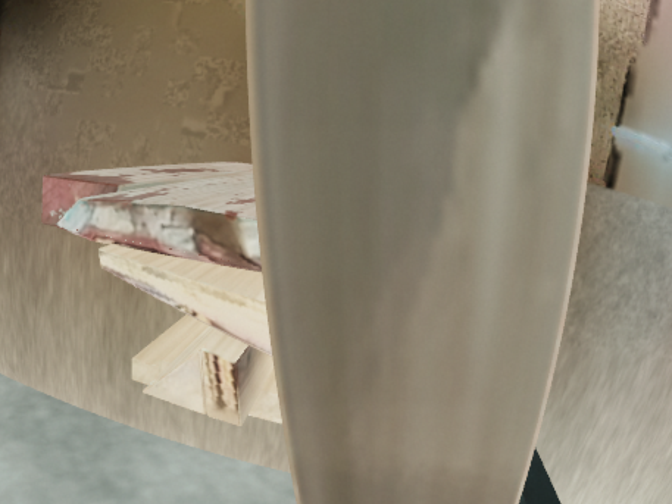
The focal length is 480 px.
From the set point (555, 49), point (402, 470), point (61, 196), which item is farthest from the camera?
point (61, 196)

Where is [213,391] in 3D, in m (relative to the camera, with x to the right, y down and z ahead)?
(-0.069, 0.077, 0.256)

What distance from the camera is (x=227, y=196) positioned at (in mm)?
318

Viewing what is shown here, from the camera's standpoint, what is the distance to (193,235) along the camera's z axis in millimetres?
264

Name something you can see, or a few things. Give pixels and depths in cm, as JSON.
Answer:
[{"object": "paint-peeled wooden plank", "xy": [205, 229], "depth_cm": 26.2}]

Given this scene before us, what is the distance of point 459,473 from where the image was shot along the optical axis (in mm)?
60

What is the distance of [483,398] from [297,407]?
0.90 inches

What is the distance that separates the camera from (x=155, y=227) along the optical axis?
265 mm

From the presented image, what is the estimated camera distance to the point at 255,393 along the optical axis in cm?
28.8

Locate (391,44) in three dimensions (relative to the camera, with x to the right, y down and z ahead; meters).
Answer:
(0.005, -0.019, 0.041)

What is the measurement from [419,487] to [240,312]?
221 mm

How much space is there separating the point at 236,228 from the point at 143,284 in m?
0.072

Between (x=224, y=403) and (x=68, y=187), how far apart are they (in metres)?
0.215

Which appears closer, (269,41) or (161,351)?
(269,41)

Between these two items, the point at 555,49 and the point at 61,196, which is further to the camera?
the point at 61,196

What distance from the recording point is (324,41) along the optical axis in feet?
0.136

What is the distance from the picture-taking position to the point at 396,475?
0.199 ft

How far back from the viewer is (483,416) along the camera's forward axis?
5.5 centimetres
